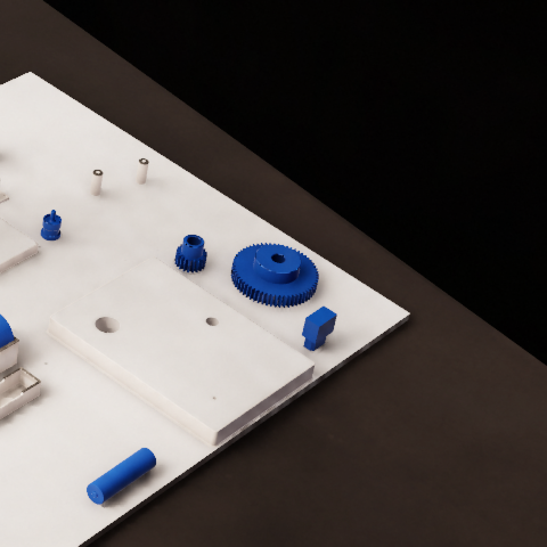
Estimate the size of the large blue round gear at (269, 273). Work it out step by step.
Real size ≈ 6.2 cm
Opposite edges: (232, 264), (316, 285)
Apparent size = √((316 − 232)² + (285 − 264)²) = 87 px
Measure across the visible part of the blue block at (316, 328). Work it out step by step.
Real size ≈ 3.2 cm
Opposite edges: (305, 347), (329, 309)
Apparent size = √((329 − 305)² + (347 − 309)²) = 45 px
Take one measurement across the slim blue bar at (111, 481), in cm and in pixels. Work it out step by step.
Real size ≈ 5.1 cm
Opposite edges: (89, 497), (153, 453)
Apparent size = √((153 − 89)² + (497 − 453)²) = 78 px
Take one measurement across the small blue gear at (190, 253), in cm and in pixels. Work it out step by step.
Real size ≈ 2.7 cm
Opposite edges: (187, 272), (195, 234)
Apparent size = √((195 − 187)² + (272 − 234)²) = 39 px
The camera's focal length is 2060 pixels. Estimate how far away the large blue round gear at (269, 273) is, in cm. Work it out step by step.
Distance from the camera = focal length × real size / apparent size = 2060 × 6.2 / 87 = 146.8 cm
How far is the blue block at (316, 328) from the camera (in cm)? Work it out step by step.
Distance from the camera = focal length × real size / apparent size = 2060 × 3.2 / 45 = 146.5 cm
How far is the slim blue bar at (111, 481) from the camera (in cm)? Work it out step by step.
Distance from the camera = focal length × real size / apparent size = 2060 × 5.1 / 78 = 134.7 cm
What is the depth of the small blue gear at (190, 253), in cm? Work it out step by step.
Distance from the camera = focal length × real size / apparent size = 2060 × 2.7 / 39 = 142.6 cm
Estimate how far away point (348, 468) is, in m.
1.364
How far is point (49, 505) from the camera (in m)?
1.272
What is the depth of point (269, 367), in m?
1.396
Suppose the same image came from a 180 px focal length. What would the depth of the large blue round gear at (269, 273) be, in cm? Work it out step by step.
Distance from the camera = focal length × real size / apparent size = 180 × 6.2 / 87 = 12.8 cm
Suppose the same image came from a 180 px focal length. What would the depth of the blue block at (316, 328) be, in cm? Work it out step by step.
Distance from the camera = focal length × real size / apparent size = 180 × 3.2 / 45 = 12.8 cm
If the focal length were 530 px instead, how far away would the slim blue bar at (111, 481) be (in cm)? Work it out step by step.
Distance from the camera = focal length × real size / apparent size = 530 × 5.1 / 78 = 34.7 cm
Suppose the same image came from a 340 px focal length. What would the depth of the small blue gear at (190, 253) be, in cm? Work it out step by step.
Distance from the camera = focal length × real size / apparent size = 340 × 2.7 / 39 = 23.5 cm
